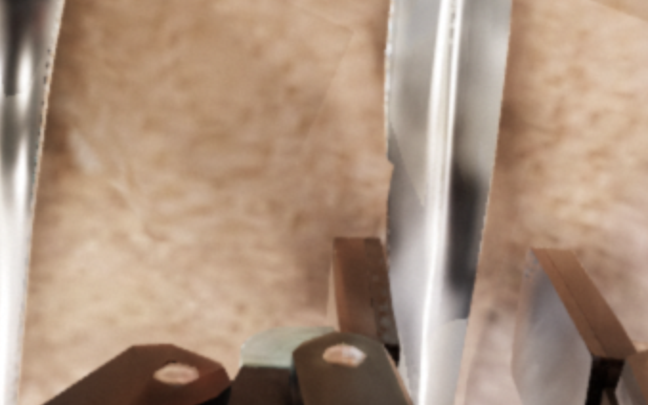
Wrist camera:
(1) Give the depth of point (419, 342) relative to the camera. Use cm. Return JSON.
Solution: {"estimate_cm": 18.7}
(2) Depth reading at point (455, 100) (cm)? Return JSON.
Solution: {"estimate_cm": 17.2}
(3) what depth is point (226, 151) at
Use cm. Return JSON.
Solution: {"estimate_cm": 17.7}
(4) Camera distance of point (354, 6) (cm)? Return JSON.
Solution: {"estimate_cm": 17.3}
